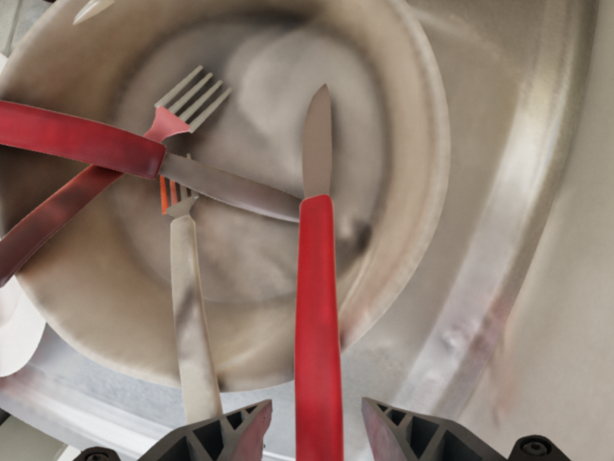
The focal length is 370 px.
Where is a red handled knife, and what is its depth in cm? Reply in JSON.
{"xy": [326, 428], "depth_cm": 10.5}
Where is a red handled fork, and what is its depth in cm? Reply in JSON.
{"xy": [39, 233], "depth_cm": 11.5}
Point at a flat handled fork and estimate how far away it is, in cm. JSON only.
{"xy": [192, 321], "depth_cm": 13.2}
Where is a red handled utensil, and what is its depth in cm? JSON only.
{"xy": [193, 174], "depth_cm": 14.5}
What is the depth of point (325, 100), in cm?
15.9
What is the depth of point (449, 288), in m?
0.198
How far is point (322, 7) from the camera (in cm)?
13.6
